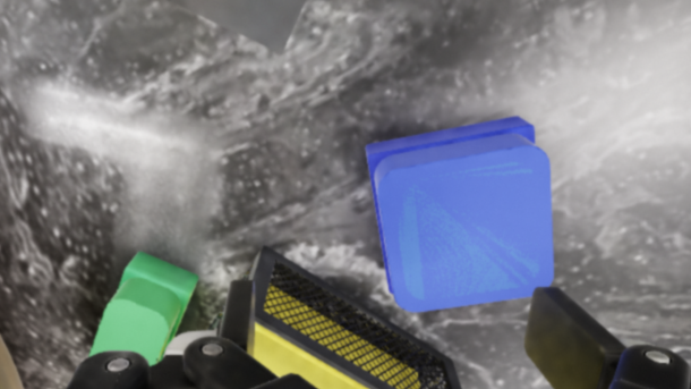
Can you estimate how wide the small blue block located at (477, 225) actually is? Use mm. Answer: About 62 millimetres
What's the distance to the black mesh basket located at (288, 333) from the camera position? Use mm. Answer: About 202 millimetres
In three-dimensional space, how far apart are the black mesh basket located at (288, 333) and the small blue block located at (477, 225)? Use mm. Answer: About 80 millimetres
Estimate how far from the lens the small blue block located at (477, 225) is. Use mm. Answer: About 201 millimetres
